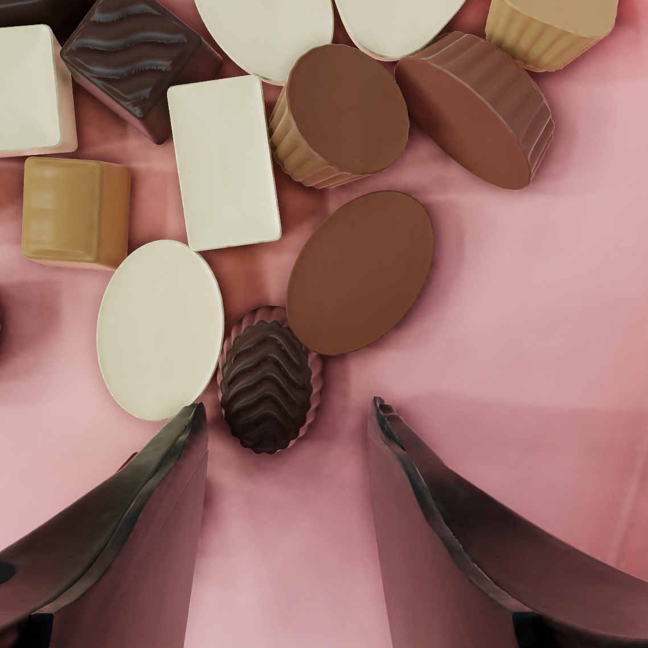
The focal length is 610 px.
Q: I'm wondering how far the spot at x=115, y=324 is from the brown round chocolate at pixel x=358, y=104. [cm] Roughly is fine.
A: about 7 cm
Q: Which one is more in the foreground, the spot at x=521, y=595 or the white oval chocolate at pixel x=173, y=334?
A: the spot at x=521, y=595
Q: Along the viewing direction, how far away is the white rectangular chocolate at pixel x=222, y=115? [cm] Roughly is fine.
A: about 13 cm
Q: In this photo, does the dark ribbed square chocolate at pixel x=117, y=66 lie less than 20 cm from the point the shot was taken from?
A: yes
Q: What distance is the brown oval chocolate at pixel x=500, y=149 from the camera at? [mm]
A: about 134 mm
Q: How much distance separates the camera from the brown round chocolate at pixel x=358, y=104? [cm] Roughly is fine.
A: about 13 cm
